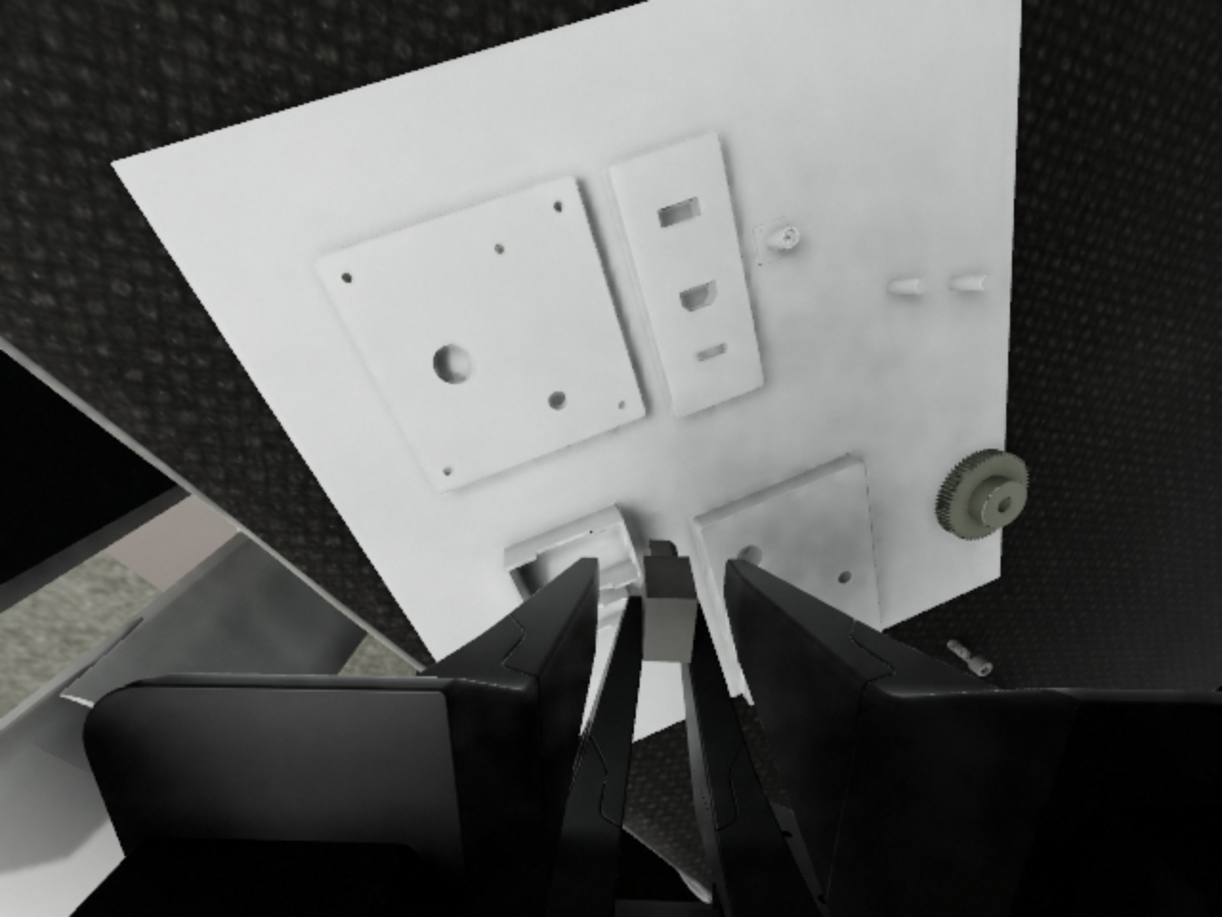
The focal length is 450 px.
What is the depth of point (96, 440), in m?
0.306
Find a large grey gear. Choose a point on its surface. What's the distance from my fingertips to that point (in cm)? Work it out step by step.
Where the fingertips would meet: pixel (661, 580), depth ≈ 10.7 cm
Large grey gear: pixel (969, 490), depth ≈ 28.7 cm
Forward = object depth − fingertip depth = 28.7 − 10.7 = 18.0 cm
Right of the fingertips ≈ 21.8 cm
Down from the fingertips ≈ -0.9 cm
Distance = √(forward² + right² + down²) = √(18.0² + 21.8² + (-0.9)²) = 28.3 cm
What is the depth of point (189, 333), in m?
0.186
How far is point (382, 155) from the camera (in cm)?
17.5
